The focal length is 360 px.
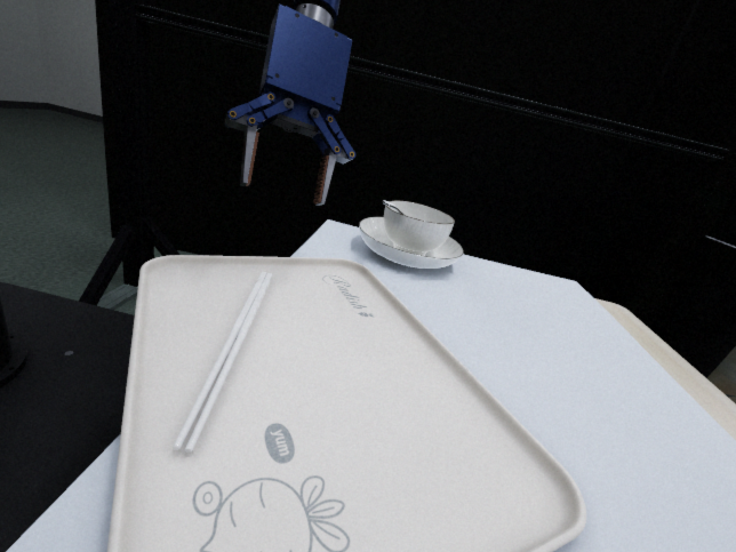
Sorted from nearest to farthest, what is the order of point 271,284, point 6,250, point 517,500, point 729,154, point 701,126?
point 517,500 < point 271,284 < point 729,154 < point 701,126 < point 6,250

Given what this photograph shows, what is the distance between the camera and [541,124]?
1473 mm

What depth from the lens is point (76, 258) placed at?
165.1 cm

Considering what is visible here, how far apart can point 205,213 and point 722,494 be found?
197.9 cm

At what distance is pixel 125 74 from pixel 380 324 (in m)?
1.349

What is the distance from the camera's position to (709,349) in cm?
121.2

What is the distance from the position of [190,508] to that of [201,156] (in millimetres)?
1836

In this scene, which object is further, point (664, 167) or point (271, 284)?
point (664, 167)

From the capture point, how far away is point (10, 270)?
146.9 cm

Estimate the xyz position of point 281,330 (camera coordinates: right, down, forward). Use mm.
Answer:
(-81, 52, 342)

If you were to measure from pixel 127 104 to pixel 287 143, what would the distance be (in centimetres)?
63.0

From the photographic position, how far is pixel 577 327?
1.665ft

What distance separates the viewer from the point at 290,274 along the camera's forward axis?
1.484ft

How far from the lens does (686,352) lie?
131.9 cm

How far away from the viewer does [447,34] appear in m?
1.433

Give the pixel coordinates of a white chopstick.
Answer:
(218,360)

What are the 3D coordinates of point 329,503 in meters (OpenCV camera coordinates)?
(-0.022, 0.128, 0.205)
